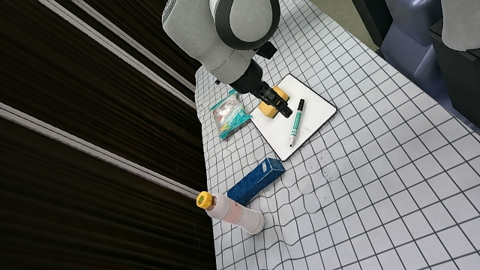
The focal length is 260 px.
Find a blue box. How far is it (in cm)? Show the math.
Location: (238, 195)
Edges: (249, 173), (262, 188)
Size in the image = sqrt((262 - 249)**2 + (188 - 173)**2) = 20 px
Actual size ~ 6.3 cm
Depth = focal length * actual size / size in the image = 260 * 6.3 / 20 = 81.9 cm
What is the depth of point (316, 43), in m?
0.975
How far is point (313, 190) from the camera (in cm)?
69.2
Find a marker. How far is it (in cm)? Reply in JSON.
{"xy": [296, 121], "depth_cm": 82.1}
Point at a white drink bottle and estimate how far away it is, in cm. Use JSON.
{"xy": [253, 219], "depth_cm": 72.0}
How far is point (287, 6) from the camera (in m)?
1.250
